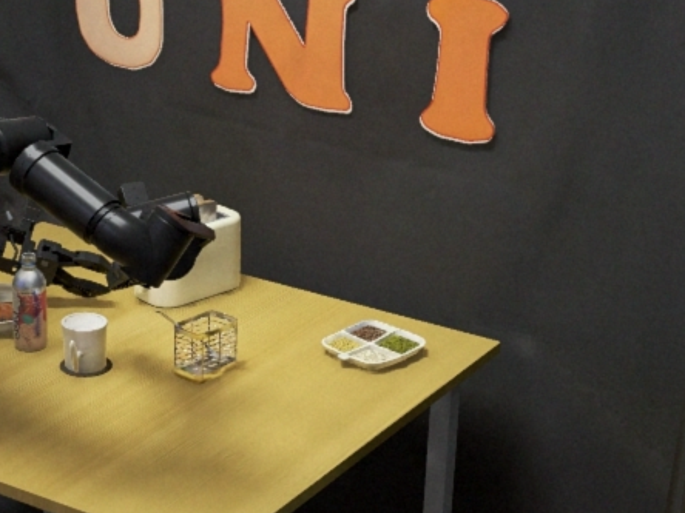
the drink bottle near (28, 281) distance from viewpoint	314 centimetres.
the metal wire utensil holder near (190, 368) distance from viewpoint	315 centimetres.
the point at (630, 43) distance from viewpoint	308 centimetres.
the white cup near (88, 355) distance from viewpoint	310 centimetres.
